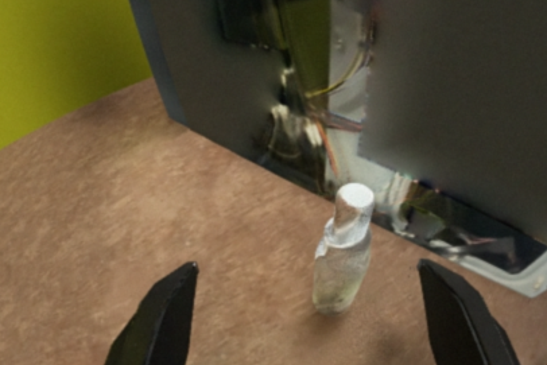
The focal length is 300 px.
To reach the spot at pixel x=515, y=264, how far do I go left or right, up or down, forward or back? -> right: 15.7 centimeters, down: 6.5 centimeters and forward: 3.8 centimeters
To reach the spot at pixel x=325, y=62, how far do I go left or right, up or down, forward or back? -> right: 1.3 centimeters, up: 5.1 centimeters and forward: 10.2 centimeters
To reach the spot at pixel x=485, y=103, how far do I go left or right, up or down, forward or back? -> right: 8.7 centimeters, up: 4.8 centimeters and forward: 4.9 centimeters
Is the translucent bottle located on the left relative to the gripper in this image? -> no
